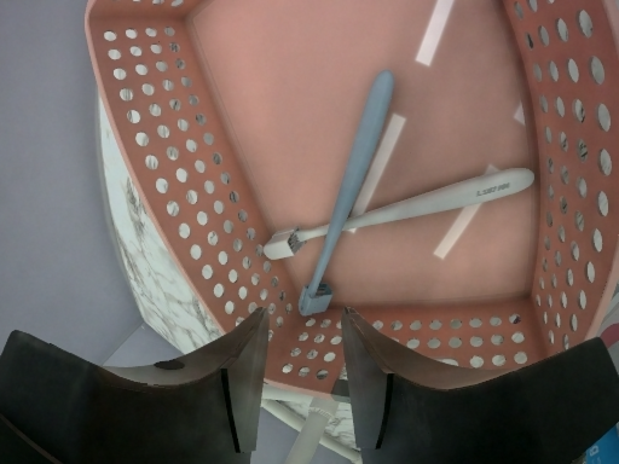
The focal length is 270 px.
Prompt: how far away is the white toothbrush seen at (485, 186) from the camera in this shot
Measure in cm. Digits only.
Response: 12.1

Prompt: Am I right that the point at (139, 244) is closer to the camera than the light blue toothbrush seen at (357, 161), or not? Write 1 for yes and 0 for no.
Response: 0

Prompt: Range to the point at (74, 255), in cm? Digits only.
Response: 31.8

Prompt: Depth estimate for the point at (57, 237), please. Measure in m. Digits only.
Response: 0.274

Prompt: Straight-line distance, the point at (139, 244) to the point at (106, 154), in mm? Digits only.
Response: 141

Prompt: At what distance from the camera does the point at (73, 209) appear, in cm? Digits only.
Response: 28.8

